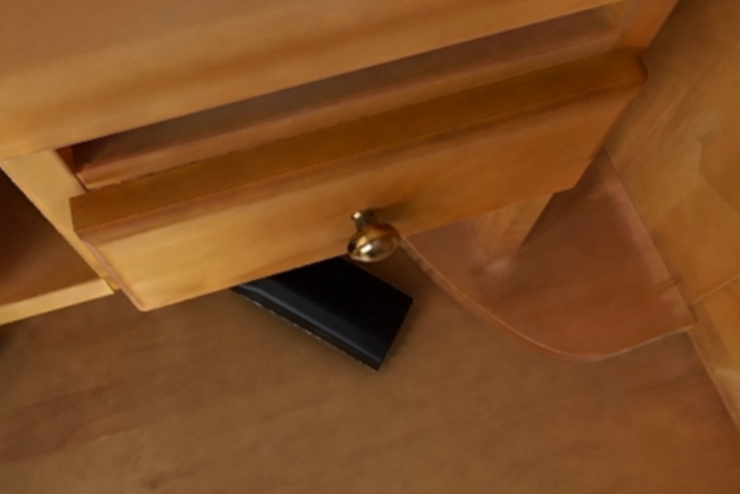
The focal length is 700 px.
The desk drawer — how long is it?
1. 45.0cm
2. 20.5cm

2

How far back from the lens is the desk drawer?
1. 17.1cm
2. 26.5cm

2

